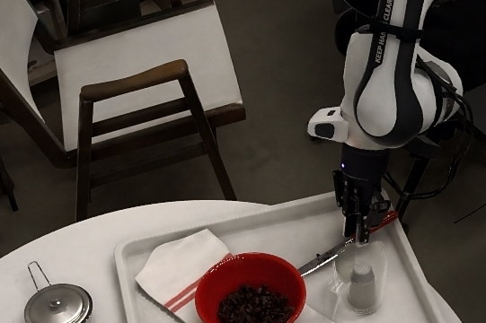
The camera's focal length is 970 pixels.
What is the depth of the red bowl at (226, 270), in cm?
144.2
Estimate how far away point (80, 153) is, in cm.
216.8
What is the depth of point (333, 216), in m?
1.615
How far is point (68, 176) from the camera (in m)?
2.739
